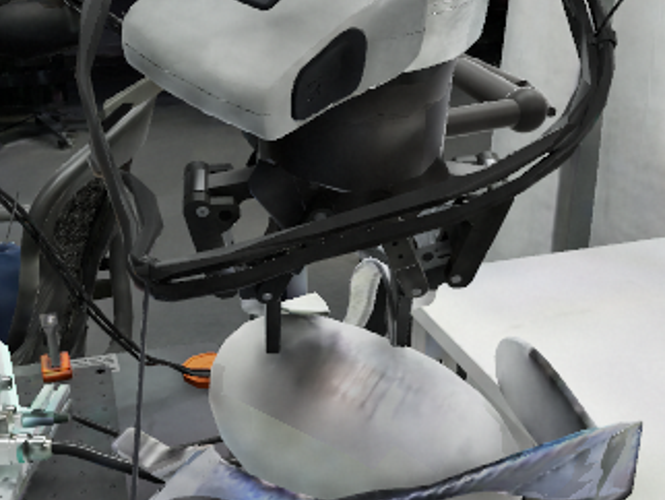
The white rounded shell at (356,401) and point (58,403) are 53 centimeters apart.
Comparing how far point (558,414) and point (58,403) are from the camera, the nearer is point (558,414).
Comparing how far point (1,368) and point (587,490) are from the camera, the farther is point (1,368).
The picture puts the white rounded shell at (356,401) at a depth of 41 centimeters.
